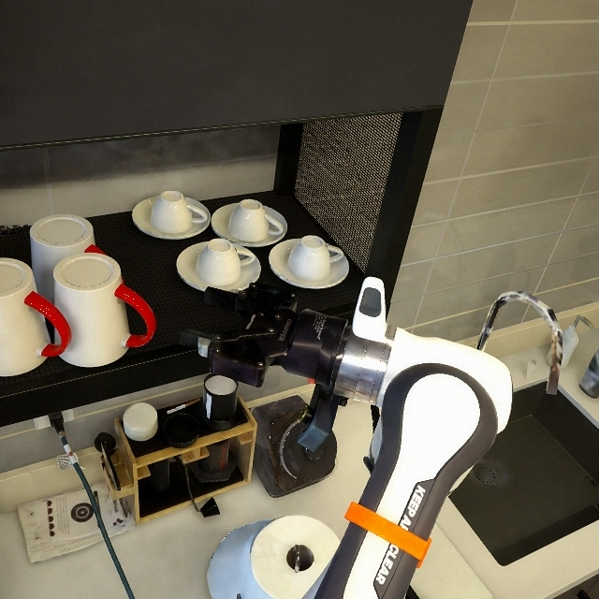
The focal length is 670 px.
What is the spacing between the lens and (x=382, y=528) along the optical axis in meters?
0.52

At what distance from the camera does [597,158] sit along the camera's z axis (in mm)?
1562

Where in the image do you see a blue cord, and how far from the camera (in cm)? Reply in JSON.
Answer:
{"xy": [68, 460], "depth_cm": 123.2}

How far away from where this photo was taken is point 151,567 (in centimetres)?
128.8

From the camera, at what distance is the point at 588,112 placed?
1.44m

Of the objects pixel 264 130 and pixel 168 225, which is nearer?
pixel 168 225

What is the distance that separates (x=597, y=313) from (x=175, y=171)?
1.47 m

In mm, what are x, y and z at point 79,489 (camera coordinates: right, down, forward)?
(-461, 396, 1393)

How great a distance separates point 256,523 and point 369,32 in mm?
907

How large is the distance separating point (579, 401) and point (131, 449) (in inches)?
47.47

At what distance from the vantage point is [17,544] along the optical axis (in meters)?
1.29

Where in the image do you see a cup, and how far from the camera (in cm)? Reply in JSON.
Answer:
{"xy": [217, 253], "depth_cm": 90.8}

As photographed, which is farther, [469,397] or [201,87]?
[201,87]

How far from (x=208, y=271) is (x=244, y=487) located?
70.3 cm

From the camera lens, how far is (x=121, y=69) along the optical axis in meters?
0.58

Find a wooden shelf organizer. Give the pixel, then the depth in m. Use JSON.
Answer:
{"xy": [145, 509], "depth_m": 1.370}

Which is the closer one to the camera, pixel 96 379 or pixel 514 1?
pixel 96 379

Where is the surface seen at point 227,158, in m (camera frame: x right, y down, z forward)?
(-0.117, -0.230, 1.087)

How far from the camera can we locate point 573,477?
1.80 m

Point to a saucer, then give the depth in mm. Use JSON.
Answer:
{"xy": [275, 264], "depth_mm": 976}

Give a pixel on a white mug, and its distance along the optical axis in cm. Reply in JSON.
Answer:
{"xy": [100, 337], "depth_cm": 76.7}

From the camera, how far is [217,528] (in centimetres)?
137.1
